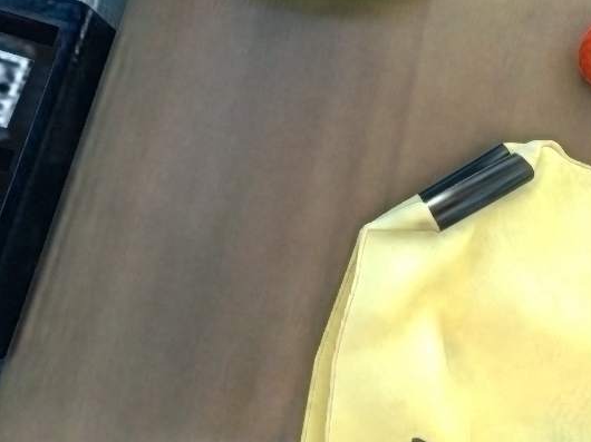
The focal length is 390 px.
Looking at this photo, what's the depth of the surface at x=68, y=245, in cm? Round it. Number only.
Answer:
20
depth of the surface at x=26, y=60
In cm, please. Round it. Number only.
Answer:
18
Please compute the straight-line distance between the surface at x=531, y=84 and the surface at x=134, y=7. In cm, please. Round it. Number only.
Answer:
21
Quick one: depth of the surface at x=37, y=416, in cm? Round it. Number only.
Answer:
20
